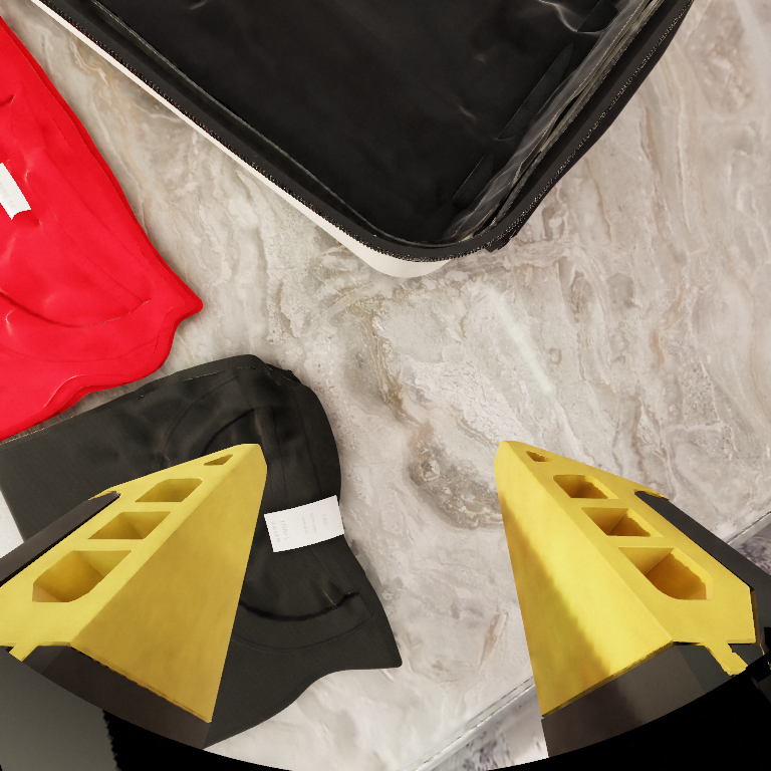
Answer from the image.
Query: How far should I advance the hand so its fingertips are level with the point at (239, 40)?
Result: 228 millimeters
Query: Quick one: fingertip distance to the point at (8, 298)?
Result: 274 millimeters
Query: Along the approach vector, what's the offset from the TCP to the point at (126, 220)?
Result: 164 millimeters
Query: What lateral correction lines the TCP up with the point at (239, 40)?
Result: left: 91 millimeters
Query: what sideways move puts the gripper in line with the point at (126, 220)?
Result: left: 166 millimeters
